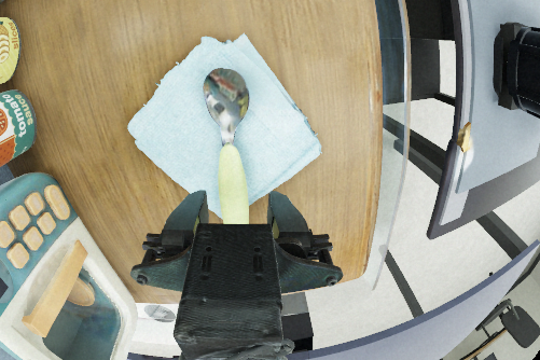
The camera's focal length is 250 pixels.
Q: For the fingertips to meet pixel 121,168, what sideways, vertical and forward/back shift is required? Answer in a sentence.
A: To bring the fingertips to pixel 121,168, the gripper must move 4.0 inches left, 0.3 inches up and 1.5 inches forward.
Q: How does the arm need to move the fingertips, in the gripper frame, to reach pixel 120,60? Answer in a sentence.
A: The end effector reaches pixel 120,60 with its fingertips after moving 3.5 inches left, 3.8 inches up and 1.5 inches forward.
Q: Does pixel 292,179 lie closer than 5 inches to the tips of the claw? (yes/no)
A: Yes
